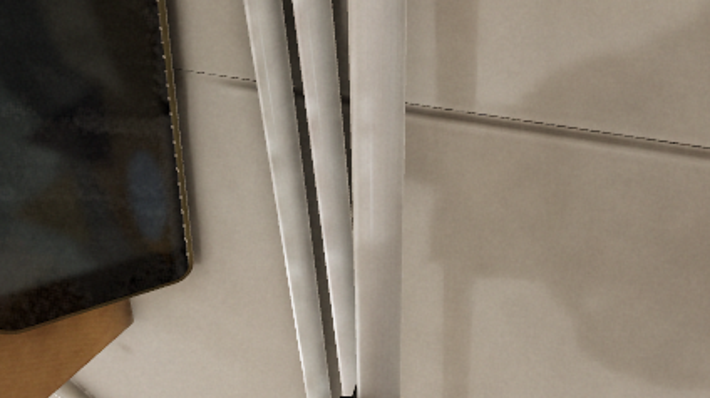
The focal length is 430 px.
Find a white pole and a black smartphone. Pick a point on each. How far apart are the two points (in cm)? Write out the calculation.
White pole: at (380, 117), depth: about 8.8 cm
Black smartphone: at (71, 136), depth: about 15.3 cm
Gap in the image plane: about 11.2 cm
Depth gap = 15.3 - 8.8 = 6.5 cm
Straight-line distance = sqrt(gap in the image plane^2 + depth gap^2) = sqrt(11.2^2 + 6.5^2) = 12.9 cm
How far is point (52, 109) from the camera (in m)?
0.15
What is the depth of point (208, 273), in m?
0.22
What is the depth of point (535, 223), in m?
0.15
